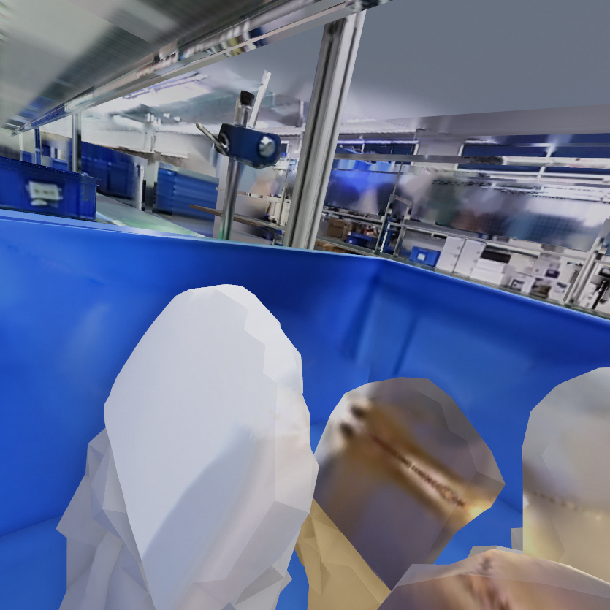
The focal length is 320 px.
**Question:** How much is the distance from the spot at pixel (203,522) to the spot at pixel (554,554)? Report lengths in inches.
**Answer:** 4.5

**Question:** Camera distance of the spot at pixel (380,517)? Report lengths in inches.
**Answer:** 5.0

**Question:** farther from camera: the spot at pixel (554,554) or the spot at pixel (203,522)?
**Answer:** spot at pixel (554,554)

